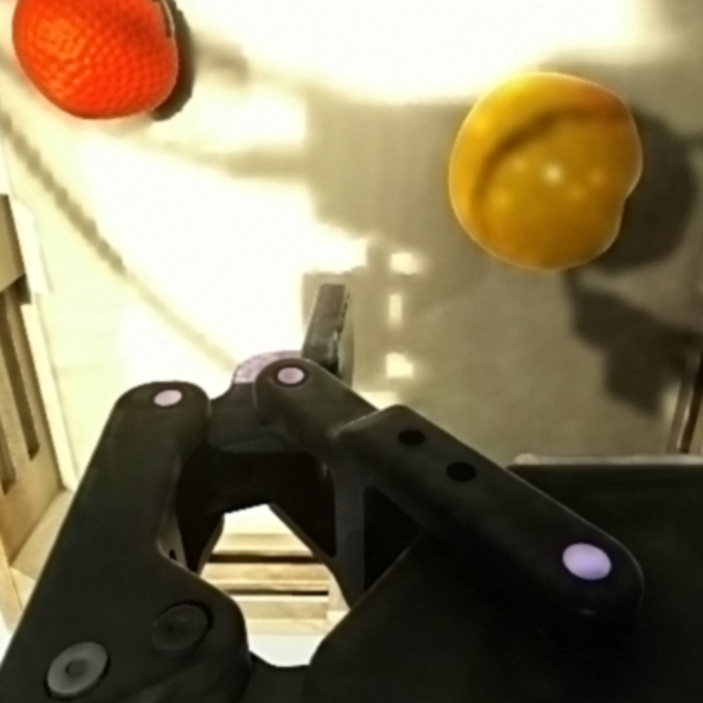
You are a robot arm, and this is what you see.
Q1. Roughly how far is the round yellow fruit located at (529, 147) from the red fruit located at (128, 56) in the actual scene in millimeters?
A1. 116 mm

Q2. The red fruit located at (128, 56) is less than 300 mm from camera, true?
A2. yes

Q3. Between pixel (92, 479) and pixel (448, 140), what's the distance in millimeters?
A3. 182 mm

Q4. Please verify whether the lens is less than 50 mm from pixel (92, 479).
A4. no

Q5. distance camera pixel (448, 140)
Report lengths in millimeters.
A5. 235 mm

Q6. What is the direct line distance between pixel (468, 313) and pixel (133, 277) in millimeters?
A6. 129 mm

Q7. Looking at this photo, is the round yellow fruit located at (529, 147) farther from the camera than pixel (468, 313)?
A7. no

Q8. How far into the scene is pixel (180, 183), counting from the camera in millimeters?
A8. 248 mm

